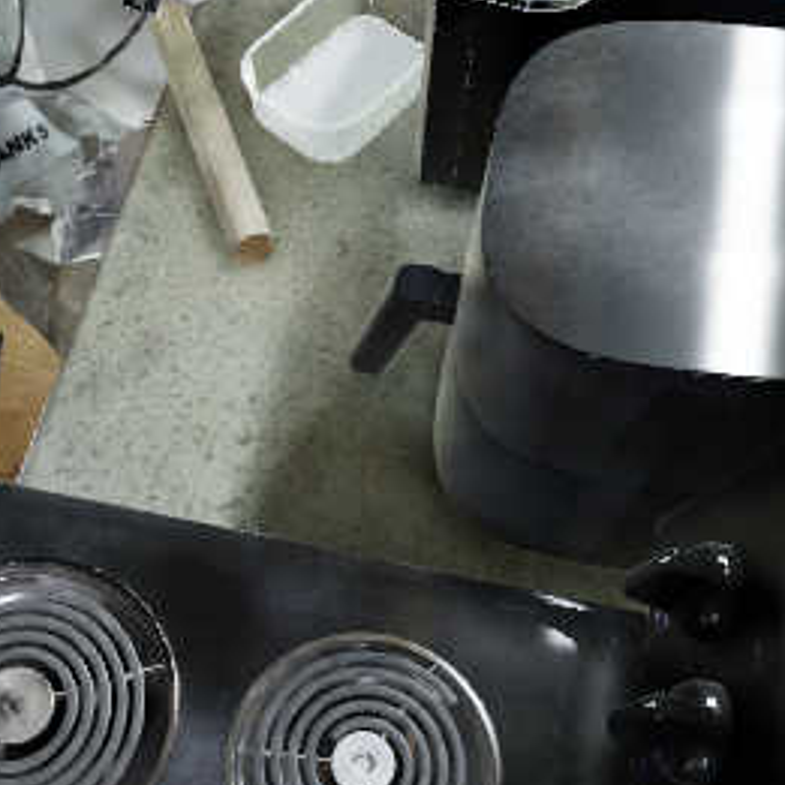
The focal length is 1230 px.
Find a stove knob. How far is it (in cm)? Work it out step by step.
Location: (690, 581)
Edge pixels: (656, 556), (733, 608)
Apparent span = √((733 - 656)² + (608 - 556)²) = 93 px
True span ≈ 4.3 cm
Distance from the camera = focal length · true span / apparent span = 1230 · 4.3 / 93 = 56.9 cm
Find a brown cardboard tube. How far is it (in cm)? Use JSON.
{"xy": [187, 67], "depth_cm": 110.1}
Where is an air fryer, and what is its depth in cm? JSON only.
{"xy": [606, 308], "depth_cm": 67.6}
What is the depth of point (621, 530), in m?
0.828
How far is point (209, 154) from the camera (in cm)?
106.0
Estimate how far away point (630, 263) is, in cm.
68.7
